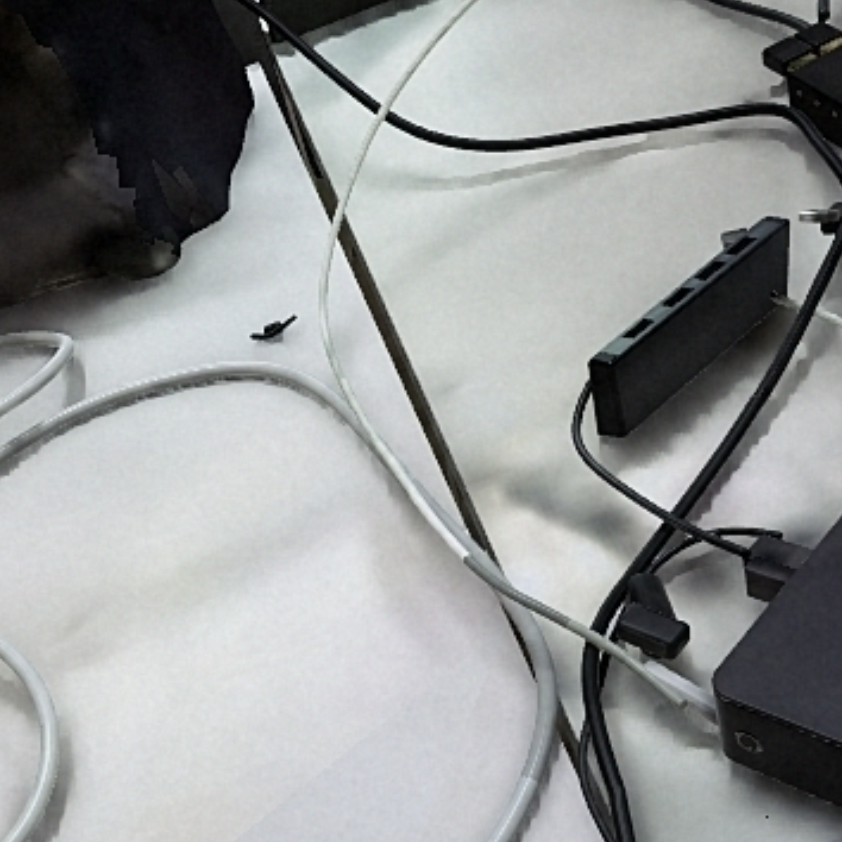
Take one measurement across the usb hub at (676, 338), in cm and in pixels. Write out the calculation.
Actual size ≈ 11.4 cm
Edges: (594, 409), (789, 242)
Size in pixels = √((789 − 594)² + (409 − 242)²) = 257 px
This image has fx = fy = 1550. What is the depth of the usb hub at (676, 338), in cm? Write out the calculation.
Distance = focal length × actual size / size in pixels = 1550 × 11.4 / 257 = 68.8 cm
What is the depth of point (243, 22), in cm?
101.3
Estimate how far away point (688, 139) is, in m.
0.798
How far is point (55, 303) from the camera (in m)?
0.885
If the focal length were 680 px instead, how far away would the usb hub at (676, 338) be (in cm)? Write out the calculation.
Distance = focal length × actual size / size in pixels = 680 × 11.4 / 257 = 30.2 cm
